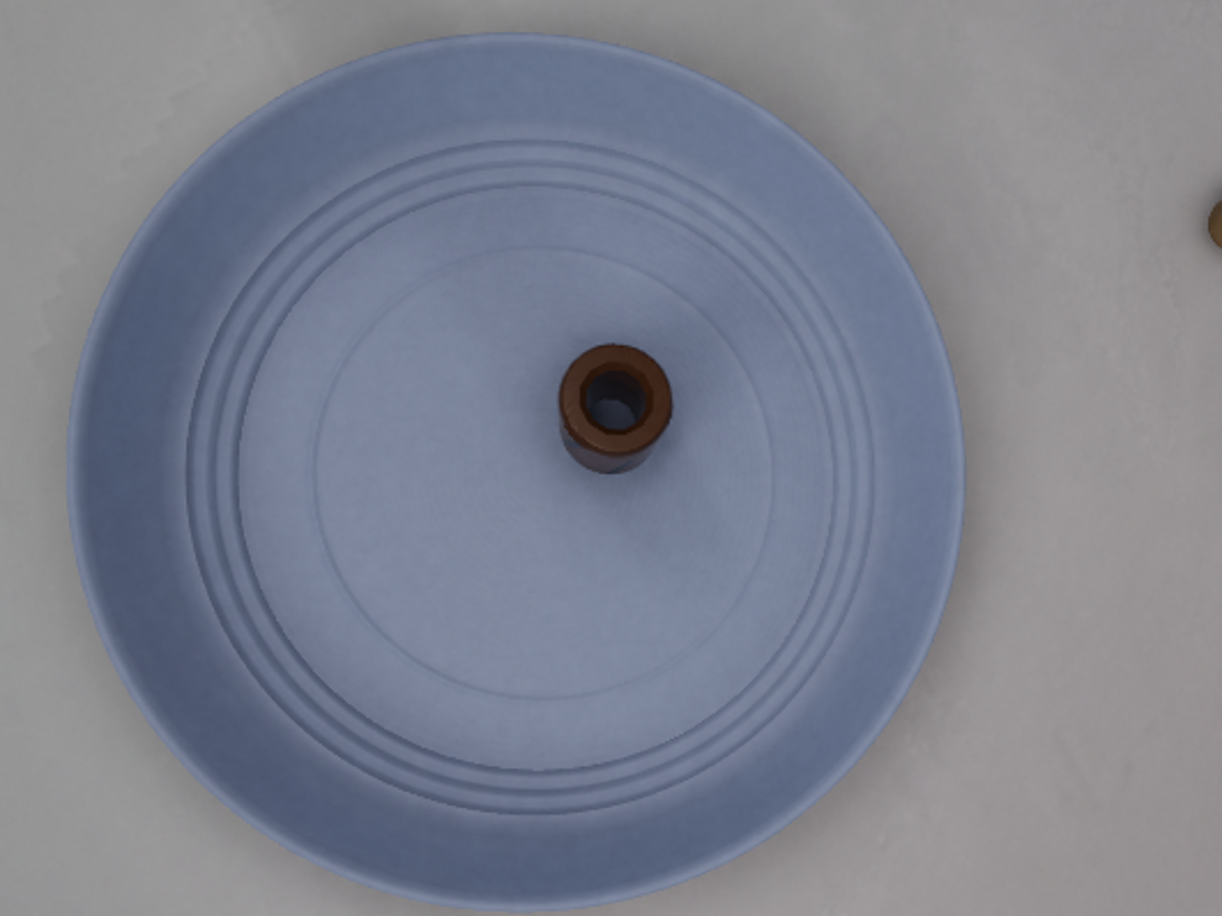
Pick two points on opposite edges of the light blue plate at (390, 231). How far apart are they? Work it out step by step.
Actual span ≈ 20.2 cm
Edges: (67, 472), (965, 472)
Span in pixels = 965 - 67 = 898 px
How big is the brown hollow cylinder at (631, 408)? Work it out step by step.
Actual span ≈ 2.6 cm
Edges: (556, 408), (674, 408)
Span in pixels = 674 - 556 = 118 px
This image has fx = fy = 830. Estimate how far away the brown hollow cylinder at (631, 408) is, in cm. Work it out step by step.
Distance = focal length * actual span / span in pixels = 830 * 2.6 / 118 = 18.3 cm
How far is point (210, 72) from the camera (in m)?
0.21
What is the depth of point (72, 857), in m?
0.19
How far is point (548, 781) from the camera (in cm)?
20.4
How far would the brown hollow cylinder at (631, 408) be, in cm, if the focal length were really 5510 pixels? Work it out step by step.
Distance = focal length * actual span / span in pixels = 5510 * 2.6 / 118 = 121.4 cm
